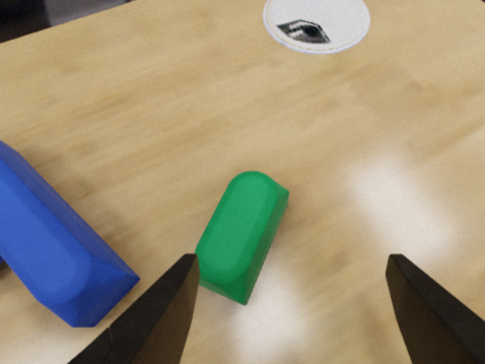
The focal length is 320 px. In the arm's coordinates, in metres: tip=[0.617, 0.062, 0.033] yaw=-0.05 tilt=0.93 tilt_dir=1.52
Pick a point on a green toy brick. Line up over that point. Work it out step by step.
Green toy brick: pixel (239, 241)
Where the gripper would land: (286, 288)
Gap right in the image ≈ -0.023 m
Gap up in the image ≈ 0.016 m
Image right, in the arm's axes = (cos(yaw), sin(yaw)) = (cos(-0.05), sin(-0.05)) = (0.999, -0.050)
Image up, in the arm's axes = (-sin(yaw), cos(yaw)) = (0.050, 0.999)
Move = gap right * image right + gap up * image up = -0.023 * (0.999, -0.050) + 0.016 * (0.050, 0.999) = (-0.022, 0.017) m
Goal = tip + move = (0.617, 0.062) + (-0.022, 0.017) = (0.595, 0.079) m
Length of the move = sqrt((-0.022)^2 + 0.017^2) = 0.028 m
Lined up to begin with (within 0.02 m)? 0.028 >= 0.02, so no
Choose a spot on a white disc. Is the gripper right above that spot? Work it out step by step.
White disc: pixel (333, 8)
Where the gripper would land: (286, 288)
Gap right in the image ≈ 0.044 m
Gap up in the image ≈ 0.230 m
Image right, in the arm's axes = (cos(yaw), sin(yaw)) = (cos(-0.05), sin(-0.05)) = (0.999, -0.050)
Image up, in the arm's axes = (-sin(yaw), cos(yaw)) = (0.050, 0.999)
Move = gap right * image right + gap up * image up = 0.044 * (0.999, -0.050) + 0.230 * (0.050, 0.999) = (0.055, 0.228) m
Goal = tip + move = (0.617, 0.062) + (0.055, 0.228) = (0.672, 0.290) m
Length of the move = sqrt(0.055^2 + 0.228^2) = 0.235 m
Lined up (within 0.02 m)? 0.235 >= 0.02, so no
